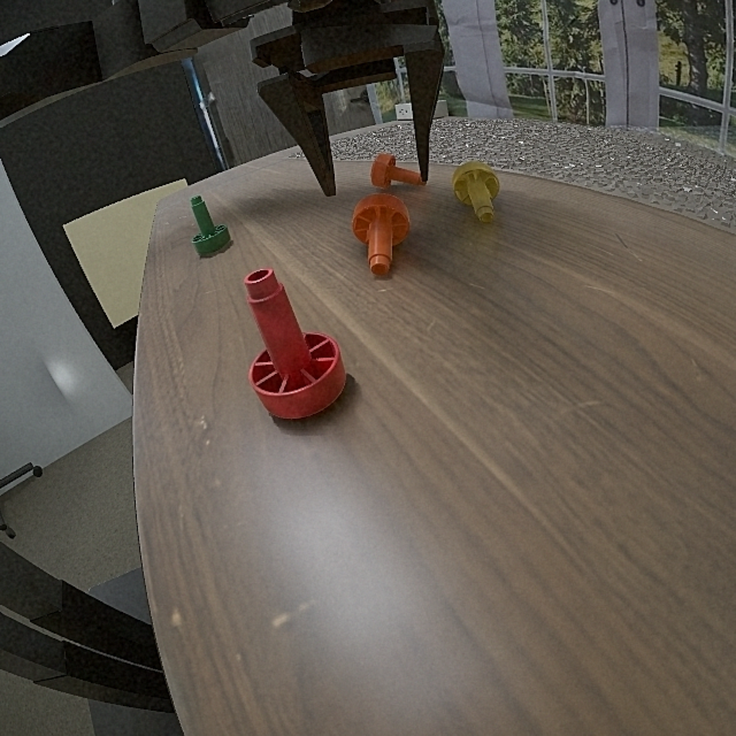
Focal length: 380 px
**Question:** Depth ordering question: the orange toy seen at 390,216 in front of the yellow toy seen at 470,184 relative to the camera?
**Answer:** Yes.

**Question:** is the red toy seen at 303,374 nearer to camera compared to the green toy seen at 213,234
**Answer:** Yes.

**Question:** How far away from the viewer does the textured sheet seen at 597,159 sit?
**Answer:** 32.5 centimeters.

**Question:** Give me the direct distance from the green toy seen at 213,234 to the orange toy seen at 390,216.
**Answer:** 17.2 centimeters.

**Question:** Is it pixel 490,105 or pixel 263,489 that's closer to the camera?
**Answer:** Pixel 263,489.

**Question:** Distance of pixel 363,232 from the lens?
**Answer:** 22.7 centimeters.

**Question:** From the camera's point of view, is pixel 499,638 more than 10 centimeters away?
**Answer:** No.

